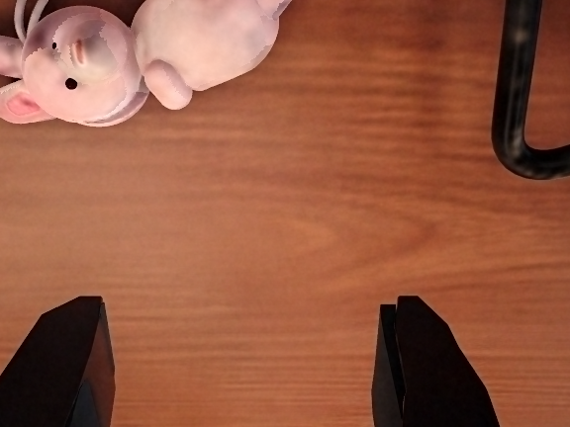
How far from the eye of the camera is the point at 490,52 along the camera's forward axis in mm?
210

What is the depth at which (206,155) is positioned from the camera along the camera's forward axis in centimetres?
22.7

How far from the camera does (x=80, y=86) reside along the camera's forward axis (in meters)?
0.179

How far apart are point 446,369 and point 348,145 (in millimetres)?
120

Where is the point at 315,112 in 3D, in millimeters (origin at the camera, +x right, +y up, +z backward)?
(10, 33, -219)

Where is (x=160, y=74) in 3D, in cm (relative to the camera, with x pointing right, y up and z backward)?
(-3.3, 3.7, -18.0)

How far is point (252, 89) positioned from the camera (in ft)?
0.704

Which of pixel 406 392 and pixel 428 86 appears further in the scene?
pixel 428 86

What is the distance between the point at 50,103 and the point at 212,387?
0.152 m

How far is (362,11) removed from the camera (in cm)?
20.2

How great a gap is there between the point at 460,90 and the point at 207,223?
0.097 metres

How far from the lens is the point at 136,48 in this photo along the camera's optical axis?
185 millimetres

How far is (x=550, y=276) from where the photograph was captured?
0.850 ft

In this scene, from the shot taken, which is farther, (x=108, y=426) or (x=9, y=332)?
(x=9, y=332)

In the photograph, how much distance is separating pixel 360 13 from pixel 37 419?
0.146m

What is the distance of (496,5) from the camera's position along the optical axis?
20.2 cm

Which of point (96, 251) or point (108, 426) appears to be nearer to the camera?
point (108, 426)
